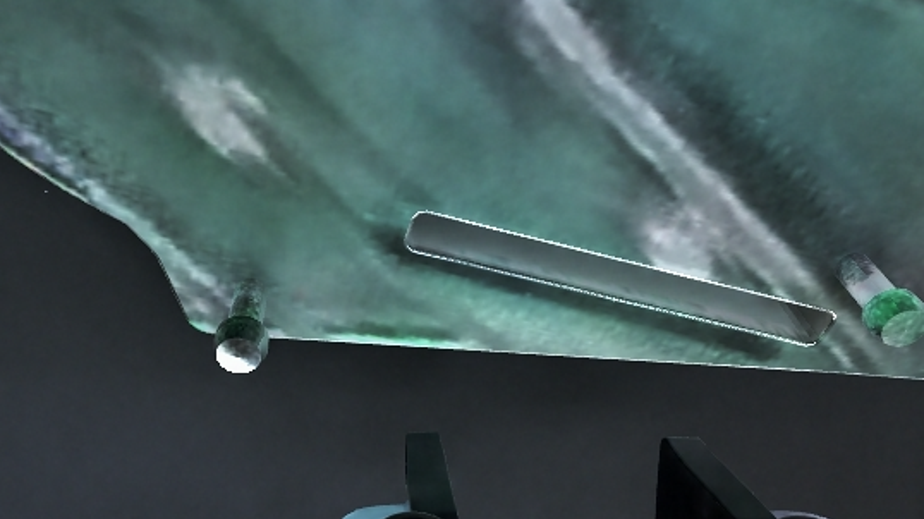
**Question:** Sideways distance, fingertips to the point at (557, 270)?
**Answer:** Around 0.3 inches right.

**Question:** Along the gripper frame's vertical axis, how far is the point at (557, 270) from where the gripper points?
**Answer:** It's 1.4 inches up.

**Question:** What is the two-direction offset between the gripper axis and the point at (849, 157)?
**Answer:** You'd move 2.4 inches right and 2.5 inches up.

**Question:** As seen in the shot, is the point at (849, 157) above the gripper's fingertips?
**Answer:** Yes.

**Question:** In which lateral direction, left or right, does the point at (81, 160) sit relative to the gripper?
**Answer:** left

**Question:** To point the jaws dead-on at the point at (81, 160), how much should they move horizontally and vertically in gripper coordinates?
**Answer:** It's 3.7 inches left and 2.4 inches up.

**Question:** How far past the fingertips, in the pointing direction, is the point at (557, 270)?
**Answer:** 1.3 inches forward.

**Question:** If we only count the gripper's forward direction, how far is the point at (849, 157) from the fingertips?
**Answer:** Around 0.6 inches to go.

